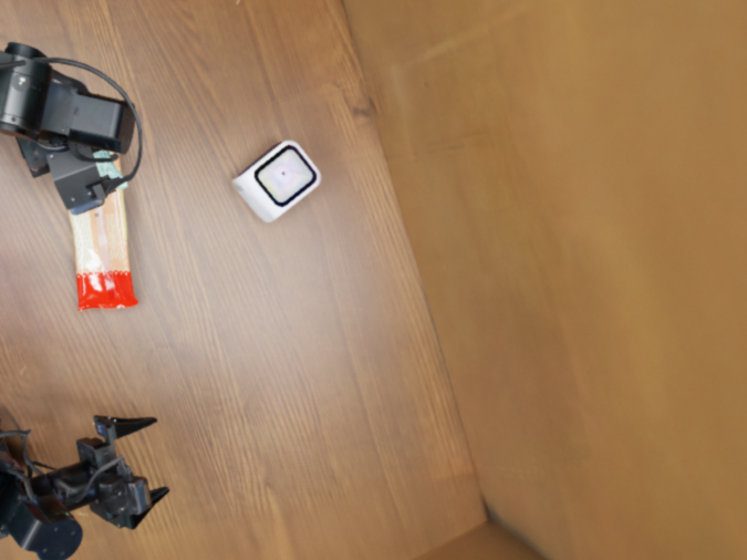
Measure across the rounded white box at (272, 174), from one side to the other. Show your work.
Physical span ≈ 9.3 cm
Opposite edges: (259, 157), (296, 203)
Span in pixels = √((296 - 259)² + (203 - 157)²) = 59 px
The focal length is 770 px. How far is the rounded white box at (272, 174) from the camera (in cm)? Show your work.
Distance from the camera = focal length · physical span / span in pixels = 770 · 9.3 / 59 = 121.4 cm
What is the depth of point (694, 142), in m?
0.673
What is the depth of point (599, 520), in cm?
107.7
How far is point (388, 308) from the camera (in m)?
1.369
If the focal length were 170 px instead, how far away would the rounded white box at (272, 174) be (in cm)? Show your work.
Distance from the camera = focal length · physical span / span in pixels = 170 · 9.3 / 59 = 26.8 cm
